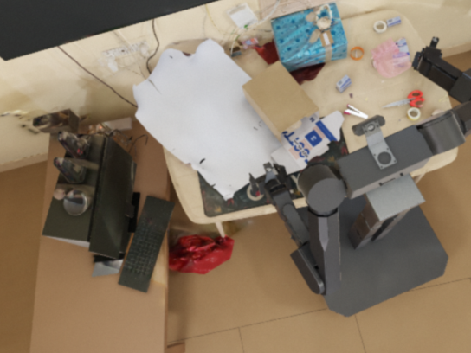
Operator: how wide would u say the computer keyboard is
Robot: ~0.15 metres
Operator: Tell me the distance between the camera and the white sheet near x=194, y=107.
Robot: ~2.18 metres
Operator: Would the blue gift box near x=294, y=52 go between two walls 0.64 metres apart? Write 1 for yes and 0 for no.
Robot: 1
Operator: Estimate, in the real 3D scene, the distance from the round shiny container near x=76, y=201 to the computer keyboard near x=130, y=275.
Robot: ~0.52 metres
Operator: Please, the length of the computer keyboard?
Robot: ~0.44 metres
